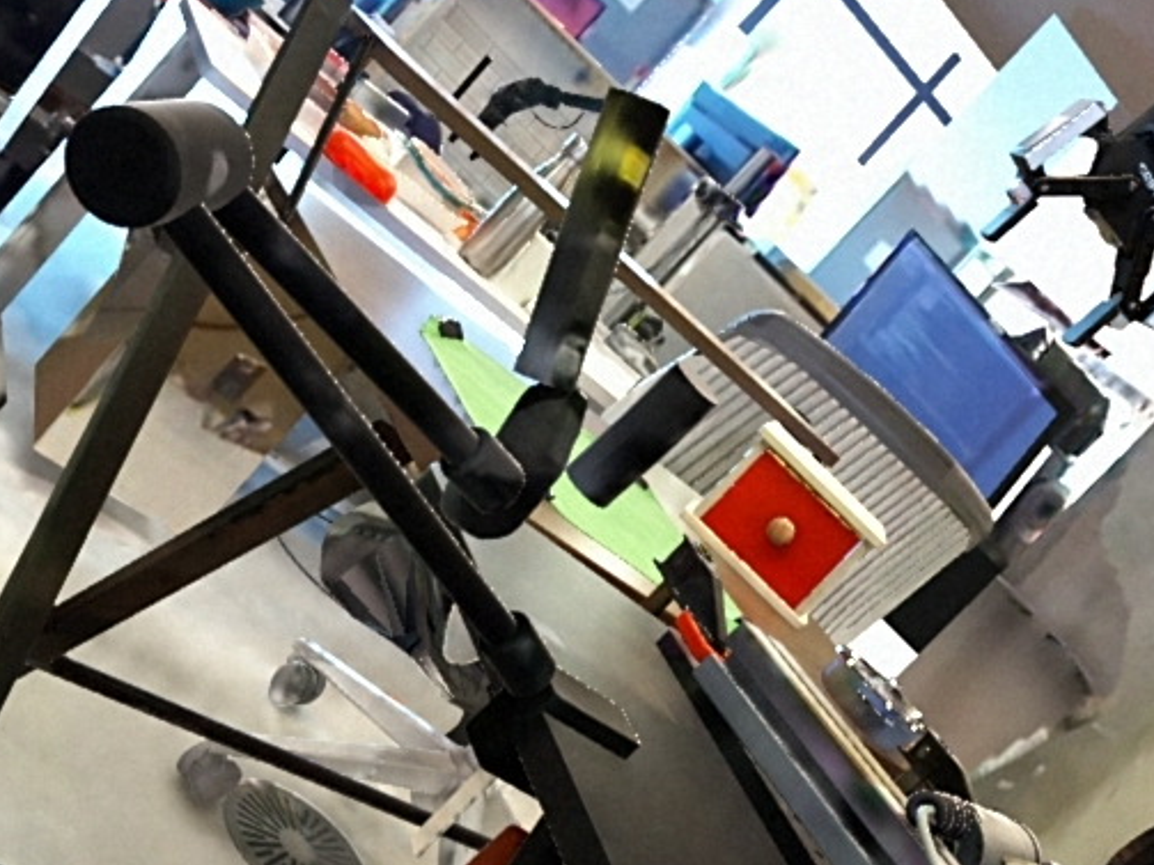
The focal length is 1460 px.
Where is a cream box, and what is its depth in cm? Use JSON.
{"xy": [781, 512], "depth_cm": 127.6}
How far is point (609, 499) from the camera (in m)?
0.59
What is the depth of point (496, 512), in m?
0.59
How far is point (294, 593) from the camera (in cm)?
242.9
